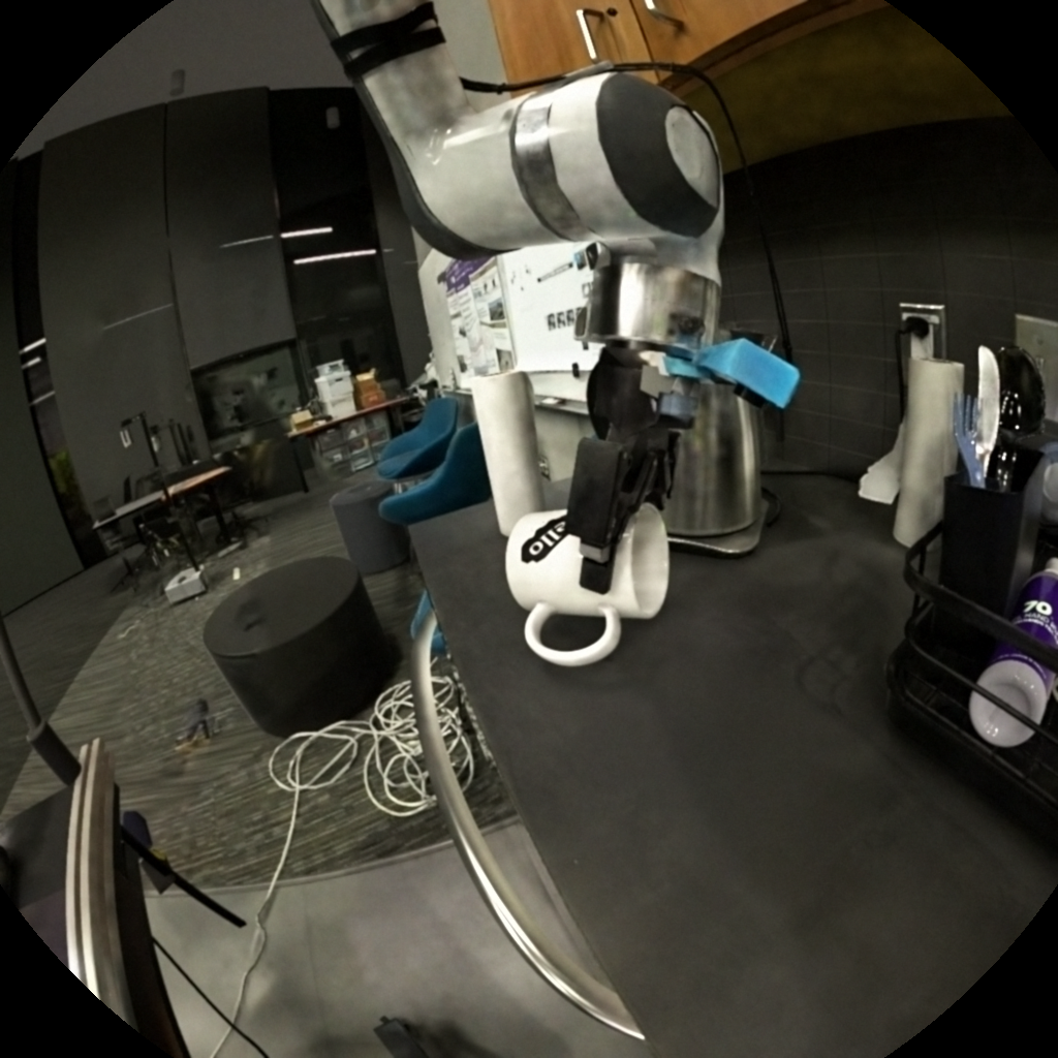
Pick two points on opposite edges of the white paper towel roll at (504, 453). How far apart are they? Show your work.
True size ≈ 6.6 cm
Edges: (485, 458), (538, 447)
Size in pixels = √((538 - 485)² + (458 - 447)²) = 54 px
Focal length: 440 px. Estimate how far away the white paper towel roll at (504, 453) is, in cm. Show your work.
Distance = focal length · true size / size in pixels = 440 · 6.6 / 54 = 53.8 cm
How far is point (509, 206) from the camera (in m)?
0.18
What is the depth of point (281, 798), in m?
1.09
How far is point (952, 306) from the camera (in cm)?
29.7
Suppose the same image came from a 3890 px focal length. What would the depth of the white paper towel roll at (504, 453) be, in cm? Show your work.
Distance = focal length · true size / size in pixels = 3890 · 6.6 / 54 = 475.4 cm
